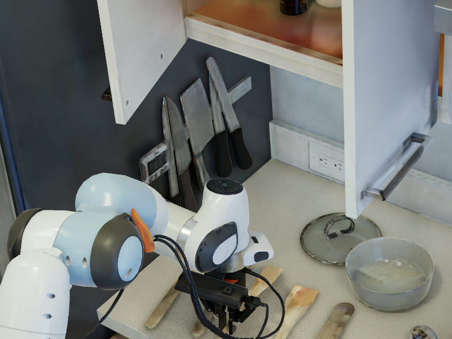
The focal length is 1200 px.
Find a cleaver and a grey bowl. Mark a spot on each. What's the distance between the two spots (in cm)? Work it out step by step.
Cleaver: pixel (197, 116), depth ≈ 255.9 cm
Grey bowl: pixel (375, 264), depth ≈ 252.5 cm
Difference across the image ≈ 48.9 cm
Depth difference = 255.9 - 252.5 = 3.4 cm
Straight-line distance = √(difference across the image² + depth difference²) = √(48.9² + 3.4²) = 49.0 cm
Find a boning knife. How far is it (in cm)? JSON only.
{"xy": [220, 147], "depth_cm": 266.0}
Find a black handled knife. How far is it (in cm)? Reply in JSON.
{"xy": [244, 157], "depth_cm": 275.3}
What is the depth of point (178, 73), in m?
2.48
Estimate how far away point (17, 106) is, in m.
2.12
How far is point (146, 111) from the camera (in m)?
2.43
